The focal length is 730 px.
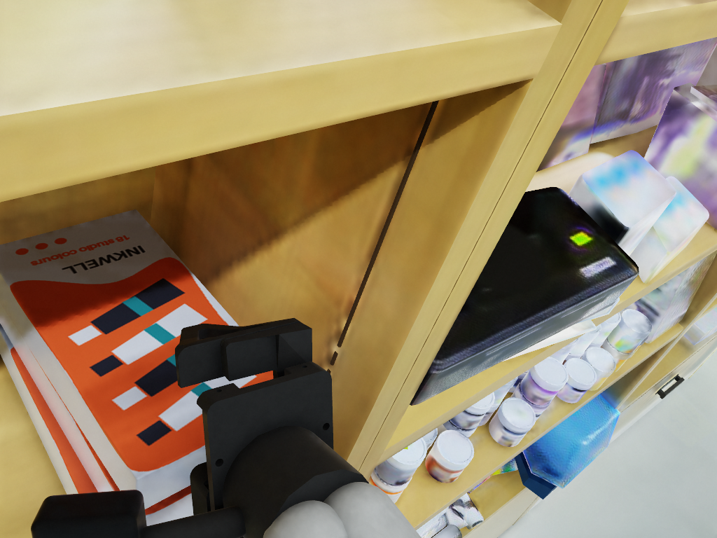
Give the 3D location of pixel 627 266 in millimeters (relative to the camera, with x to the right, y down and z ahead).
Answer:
(248, -2, 673)

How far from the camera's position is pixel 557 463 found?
4.546 ft

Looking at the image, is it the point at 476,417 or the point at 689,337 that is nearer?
the point at 476,417

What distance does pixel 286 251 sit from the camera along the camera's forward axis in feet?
1.662

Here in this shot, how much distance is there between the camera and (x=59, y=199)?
0.575 meters

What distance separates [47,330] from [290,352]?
0.181 metres

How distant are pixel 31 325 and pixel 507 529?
168.9cm

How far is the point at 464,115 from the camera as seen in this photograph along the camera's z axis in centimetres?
35.3

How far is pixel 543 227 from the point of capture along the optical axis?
2.223 ft

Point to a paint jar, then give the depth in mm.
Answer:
(638,328), 1171 mm

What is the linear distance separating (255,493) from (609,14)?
26.2 centimetres

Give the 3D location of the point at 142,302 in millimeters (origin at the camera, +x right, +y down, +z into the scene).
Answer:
(-144, 23, 485)

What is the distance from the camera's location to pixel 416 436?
2.034 feet

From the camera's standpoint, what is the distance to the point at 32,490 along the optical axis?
19.26 inches

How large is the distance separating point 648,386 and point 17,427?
5.218 ft

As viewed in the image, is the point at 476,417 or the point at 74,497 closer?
the point at 74,497

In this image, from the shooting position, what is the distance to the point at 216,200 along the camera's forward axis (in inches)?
21.97

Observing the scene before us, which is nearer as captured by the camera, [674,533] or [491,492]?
[491,492]
